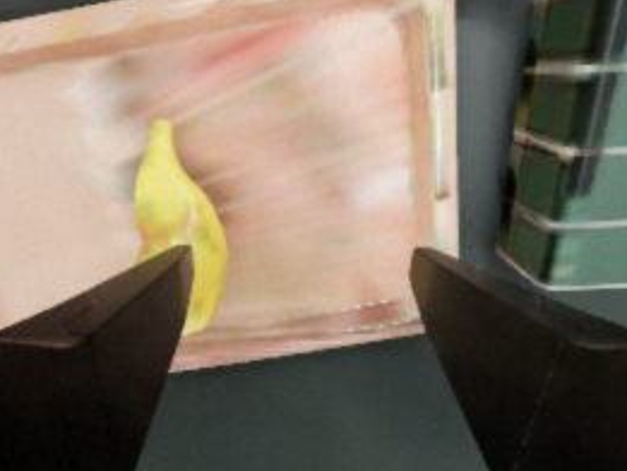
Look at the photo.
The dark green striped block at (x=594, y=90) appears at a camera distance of 12.3 centimetres.
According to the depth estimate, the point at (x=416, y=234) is 17.3 centimetres from the camera.
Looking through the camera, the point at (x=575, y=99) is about 12.7 centimetres away.
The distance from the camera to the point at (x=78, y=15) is 12.1 centimetres.
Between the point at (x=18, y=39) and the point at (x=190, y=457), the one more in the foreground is the point at (x=18, y=39).
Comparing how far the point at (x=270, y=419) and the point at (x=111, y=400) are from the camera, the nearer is the point at (x=111, y=400).
